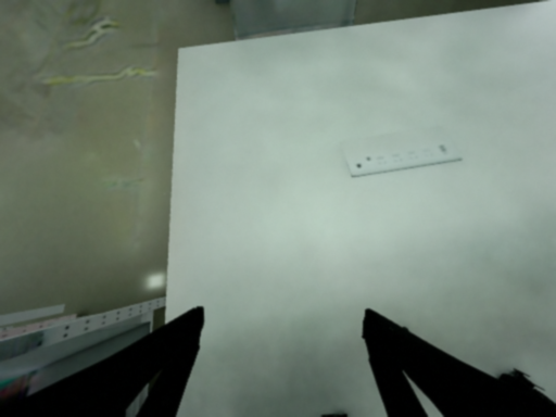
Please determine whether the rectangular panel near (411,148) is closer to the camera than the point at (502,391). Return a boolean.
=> False
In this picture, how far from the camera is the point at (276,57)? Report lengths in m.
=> 0.582 meters.
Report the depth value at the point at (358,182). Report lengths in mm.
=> 416 millimeters.
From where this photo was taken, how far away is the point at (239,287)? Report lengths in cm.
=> 34.4 centimeters.
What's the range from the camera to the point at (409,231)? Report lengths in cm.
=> 37.3 centimeters.
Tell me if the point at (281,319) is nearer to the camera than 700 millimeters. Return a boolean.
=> True
